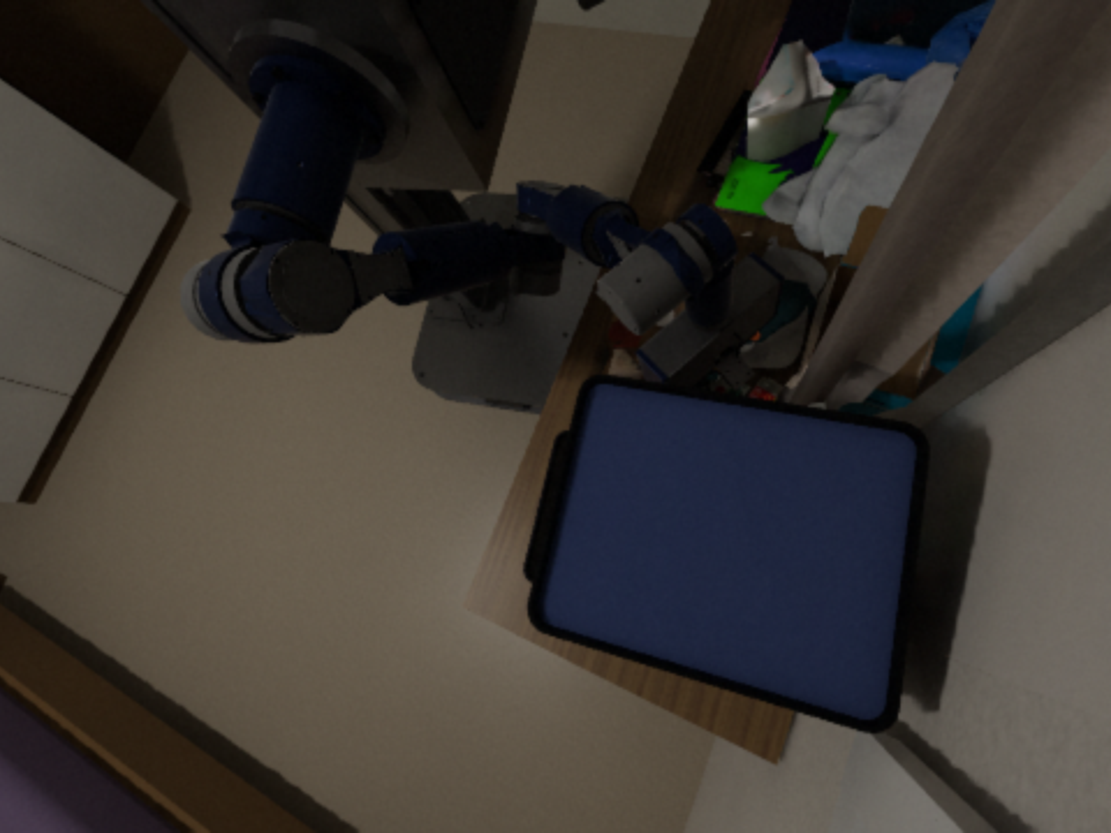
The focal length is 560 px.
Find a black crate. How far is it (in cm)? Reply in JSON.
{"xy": [857, 723], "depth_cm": 30.4}
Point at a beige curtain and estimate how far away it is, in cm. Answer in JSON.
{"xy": [984, 160], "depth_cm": 20.2}
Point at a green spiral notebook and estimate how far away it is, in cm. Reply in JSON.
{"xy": [739, 188], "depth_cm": 77.0}
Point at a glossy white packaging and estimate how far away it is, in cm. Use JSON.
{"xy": [806, 102], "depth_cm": 68.1}
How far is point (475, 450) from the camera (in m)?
1.62
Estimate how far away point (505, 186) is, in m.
1.82
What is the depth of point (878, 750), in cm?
32.0
